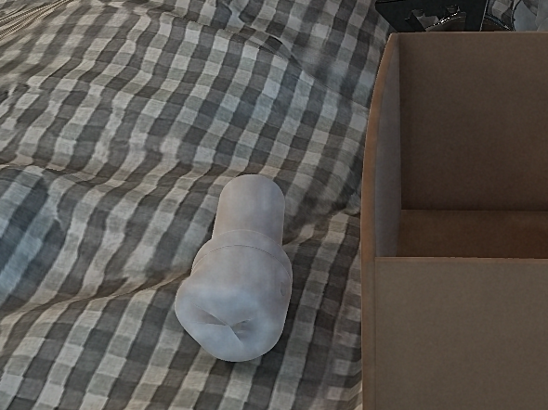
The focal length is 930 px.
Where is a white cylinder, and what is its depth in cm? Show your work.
Pixel: (238, 306)
Opposite edges: (199, 249), (291, 289)
Span in the image = √((291 - 199)² + (289 - 249)²) = 100 px
Actual span ≈ 4.5 cm
Distance = focal length · actual span / span in the image = 930 · 4.5 / 100 = 41.9 cm
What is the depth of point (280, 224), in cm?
45.2
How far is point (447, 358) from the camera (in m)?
0.296
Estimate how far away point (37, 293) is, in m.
0.454
